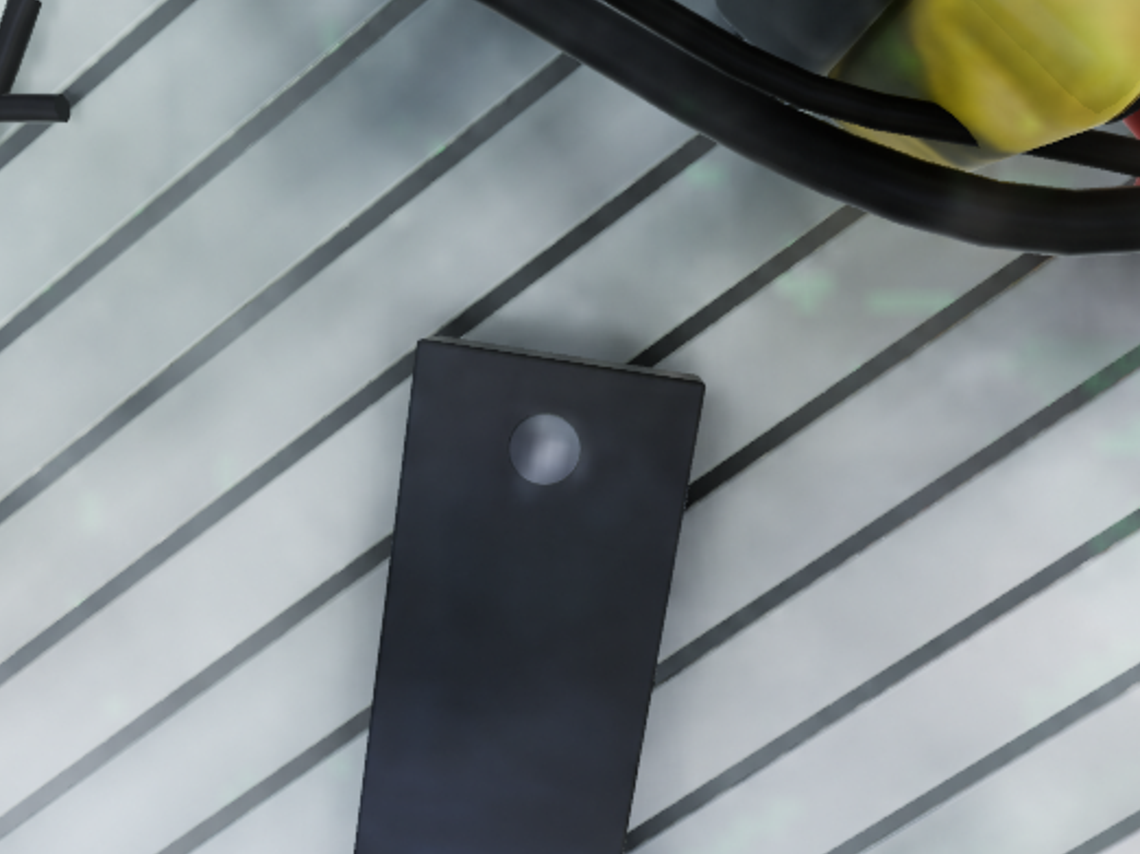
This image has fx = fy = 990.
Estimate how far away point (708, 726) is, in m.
0.227
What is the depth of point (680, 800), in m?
0.232
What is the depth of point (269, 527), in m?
0.227
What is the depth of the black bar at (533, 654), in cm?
20.8
